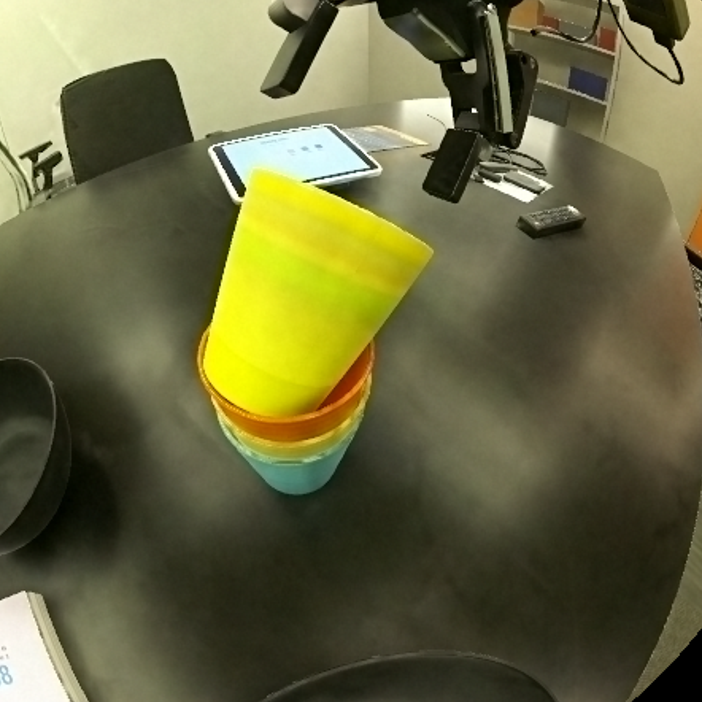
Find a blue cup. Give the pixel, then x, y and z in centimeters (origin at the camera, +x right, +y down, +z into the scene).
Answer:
[299, 478], at (-2.6, 7.0, 18.3)

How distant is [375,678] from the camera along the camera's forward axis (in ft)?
0.455

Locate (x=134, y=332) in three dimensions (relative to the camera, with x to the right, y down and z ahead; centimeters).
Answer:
(-21.9, -1.5, 31.1)

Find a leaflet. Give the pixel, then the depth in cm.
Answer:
(396, 138), 78.9 cm

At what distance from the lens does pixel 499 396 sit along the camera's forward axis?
0.291 metres

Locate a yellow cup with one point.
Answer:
[304, 307]

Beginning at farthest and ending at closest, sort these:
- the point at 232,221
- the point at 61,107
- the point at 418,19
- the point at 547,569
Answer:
the point at 61,107 > the point at 232,221 > the point at 547,569 > the point at 418,19

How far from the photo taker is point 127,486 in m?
0.211

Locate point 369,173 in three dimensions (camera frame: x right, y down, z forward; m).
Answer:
(0.037, -0.288, 0.529)

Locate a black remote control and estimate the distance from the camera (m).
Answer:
[559,224], 0.489 m

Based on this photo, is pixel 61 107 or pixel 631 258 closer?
pixel 631 258

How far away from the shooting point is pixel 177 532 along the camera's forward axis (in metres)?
0.196

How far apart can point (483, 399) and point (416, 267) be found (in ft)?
0.674

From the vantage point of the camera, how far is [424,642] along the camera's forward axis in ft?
0.539

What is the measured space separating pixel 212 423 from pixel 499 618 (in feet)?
0.833

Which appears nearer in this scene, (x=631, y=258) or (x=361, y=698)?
(x=361, y=698)

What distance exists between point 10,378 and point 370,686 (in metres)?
0.356

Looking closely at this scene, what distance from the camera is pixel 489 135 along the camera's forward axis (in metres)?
0.139

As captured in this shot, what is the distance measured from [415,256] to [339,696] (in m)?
0.229

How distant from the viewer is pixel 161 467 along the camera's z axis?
0.740ft

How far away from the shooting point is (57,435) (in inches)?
6.54
